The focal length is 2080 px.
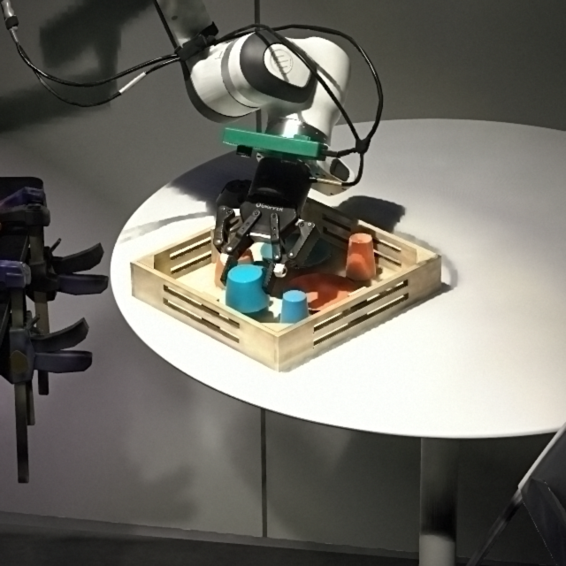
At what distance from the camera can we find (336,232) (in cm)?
286.1

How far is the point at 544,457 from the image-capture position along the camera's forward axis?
2432 mm

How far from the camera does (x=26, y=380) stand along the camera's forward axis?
2785mm

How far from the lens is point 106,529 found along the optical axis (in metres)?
4.118

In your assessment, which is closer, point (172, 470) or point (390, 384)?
point (390, 384)

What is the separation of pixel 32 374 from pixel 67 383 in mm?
1193

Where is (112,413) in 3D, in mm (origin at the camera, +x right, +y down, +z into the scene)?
(-327, 251, 3986)

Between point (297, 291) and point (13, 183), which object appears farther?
point (13, 183)

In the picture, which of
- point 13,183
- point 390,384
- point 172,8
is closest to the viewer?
point 390,384

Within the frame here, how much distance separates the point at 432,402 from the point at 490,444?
1395 millimetres

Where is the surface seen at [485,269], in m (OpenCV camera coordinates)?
(0.273, -0.019, 2.807)

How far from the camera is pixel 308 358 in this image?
260.5cm

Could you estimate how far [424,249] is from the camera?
2.749 m

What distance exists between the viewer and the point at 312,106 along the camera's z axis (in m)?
2.714

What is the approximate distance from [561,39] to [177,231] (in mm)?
895

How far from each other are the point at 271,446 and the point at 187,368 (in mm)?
1392

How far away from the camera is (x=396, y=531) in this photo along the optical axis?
4.007 meters
